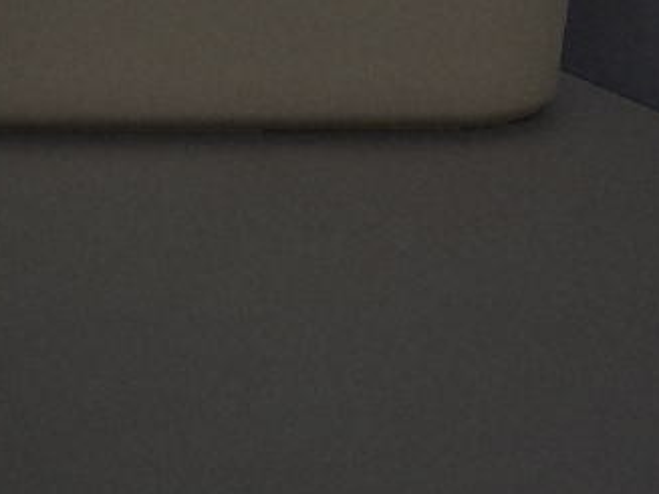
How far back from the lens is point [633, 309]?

about 7.6 in

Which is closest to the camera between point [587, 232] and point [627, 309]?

point [627, 309]

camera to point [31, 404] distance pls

about 6.3 in

